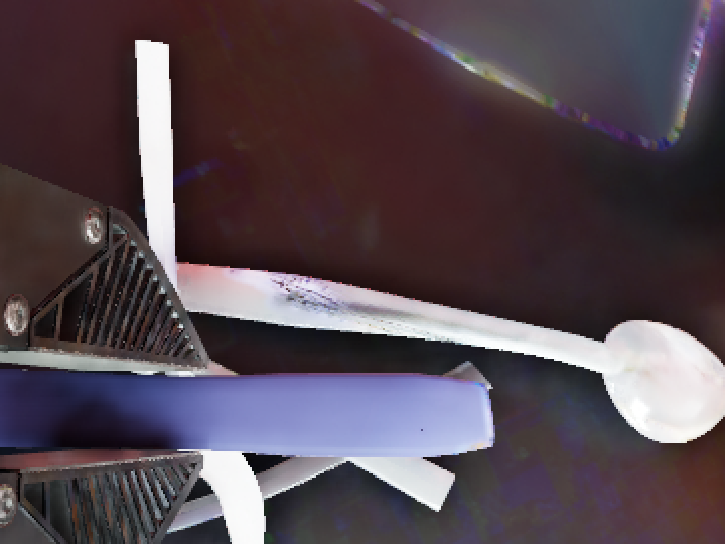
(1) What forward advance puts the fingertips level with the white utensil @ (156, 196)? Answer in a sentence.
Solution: Only counting the approach direction, the white utensil @ (156, 196) is forward of the fingertip plane by 1.7 inches.
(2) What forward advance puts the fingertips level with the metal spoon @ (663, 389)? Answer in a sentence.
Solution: Only counting the approach direction, the metal spoon @ (663, 389) is forward of the fingertip plane by 4.2 inches.
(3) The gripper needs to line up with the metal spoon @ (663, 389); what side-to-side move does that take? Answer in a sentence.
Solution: Measured sideways from the fingers, the position of the metal spoon @ (663, 389) is 4.4 inches to the right.
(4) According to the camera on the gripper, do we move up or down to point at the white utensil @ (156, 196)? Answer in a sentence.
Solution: Aiming the end effector at the white utensil @ (156, 196) requires, in the camera image, a move up.
